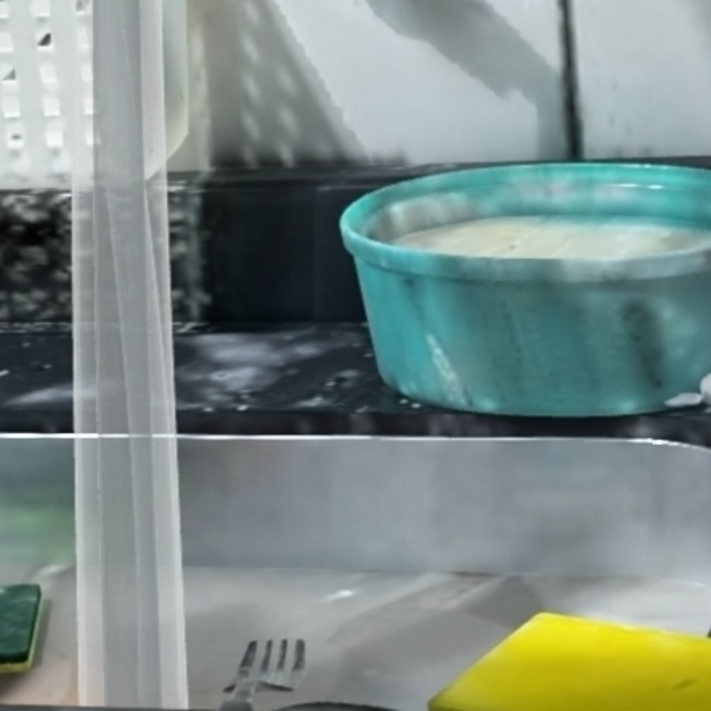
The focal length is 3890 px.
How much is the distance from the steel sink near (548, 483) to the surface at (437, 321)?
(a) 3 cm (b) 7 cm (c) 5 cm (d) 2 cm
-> (b) 7 cm
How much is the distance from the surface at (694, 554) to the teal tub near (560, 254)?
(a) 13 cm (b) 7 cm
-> (a) 13 cm
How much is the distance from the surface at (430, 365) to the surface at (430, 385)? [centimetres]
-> 1 cm
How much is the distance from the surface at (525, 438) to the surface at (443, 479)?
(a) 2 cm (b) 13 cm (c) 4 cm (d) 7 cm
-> (c) 4 cm
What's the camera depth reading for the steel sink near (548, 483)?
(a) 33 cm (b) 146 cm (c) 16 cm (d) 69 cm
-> (b) 146 cm
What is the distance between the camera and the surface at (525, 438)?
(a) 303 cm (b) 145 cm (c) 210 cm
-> (b) 145 cm
